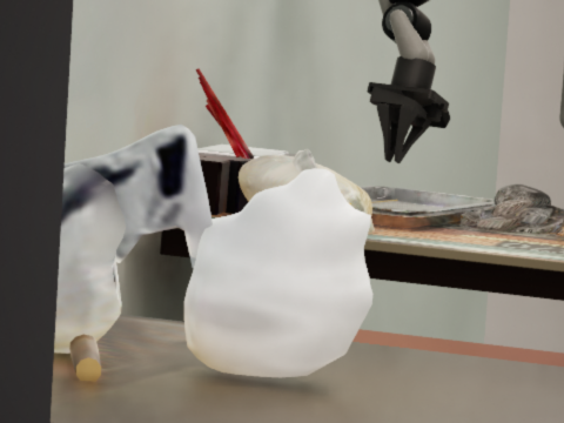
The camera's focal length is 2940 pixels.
The tray at (417,220) has a depth from the camera of 387 centimetres.
The white bag at (280,279) has a depth from the camera of 241 centimetres.
The crumpled grey rag at (529,210) has a depth from the camera of 398 centimetres.
